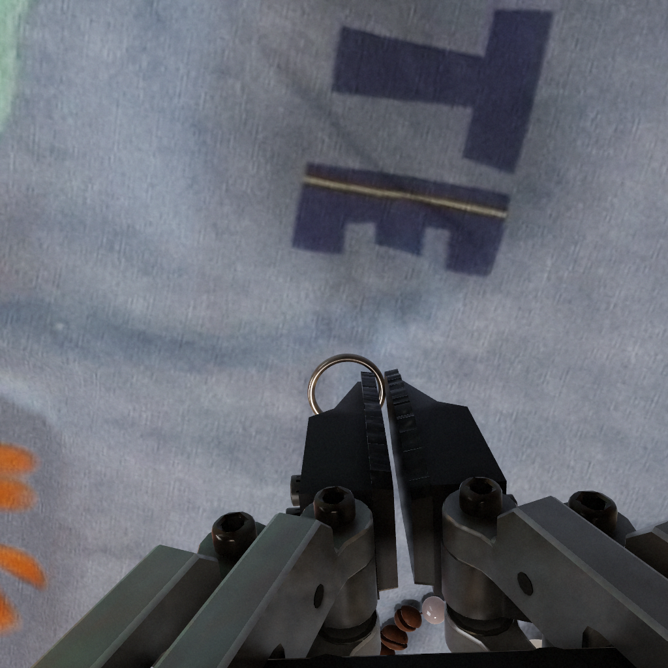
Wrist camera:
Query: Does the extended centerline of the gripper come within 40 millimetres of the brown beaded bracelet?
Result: nope
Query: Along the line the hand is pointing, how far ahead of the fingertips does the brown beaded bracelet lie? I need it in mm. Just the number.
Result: 22
